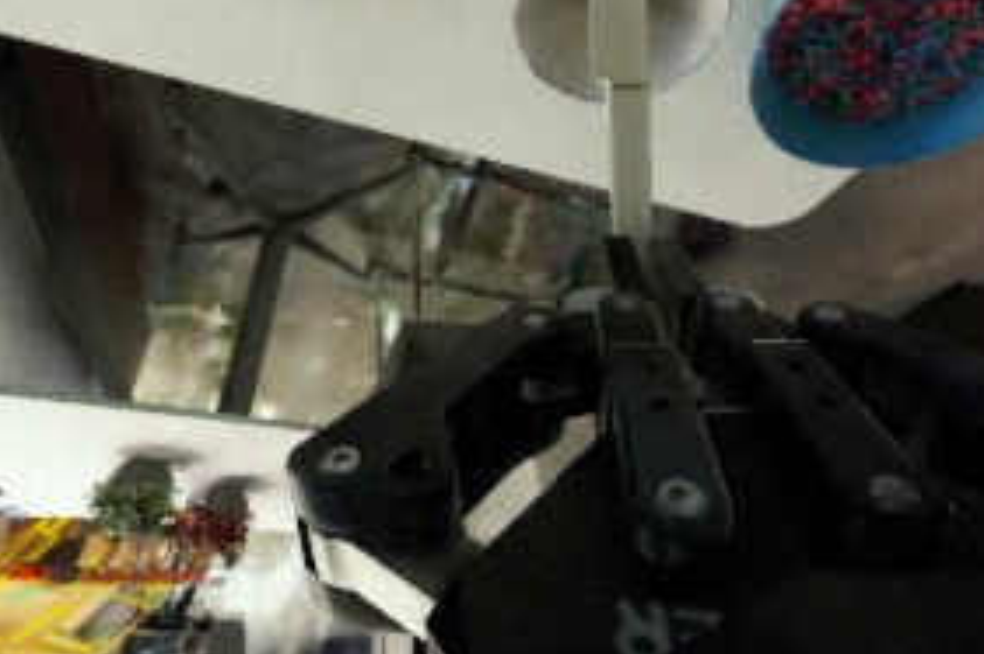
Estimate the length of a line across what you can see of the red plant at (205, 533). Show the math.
True size: about 15.1 cm
Edge pixels: (190, 559), (234, 486)
Size in the image = sqrt((234 - 190)^2 + (559 - 486)^2) = 85 px
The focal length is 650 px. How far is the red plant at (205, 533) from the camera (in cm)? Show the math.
Depth = focal length * true size / size in the image = 650 * 15.1 / 85 = 115.5 cm
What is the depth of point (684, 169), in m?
0.509
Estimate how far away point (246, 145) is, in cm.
152.7
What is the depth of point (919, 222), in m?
1.814
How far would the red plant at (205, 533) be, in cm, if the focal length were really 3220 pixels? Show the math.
Depth = focal length * true size / size in the image = 3220 * 15.1 / 85 = 572.0 cm
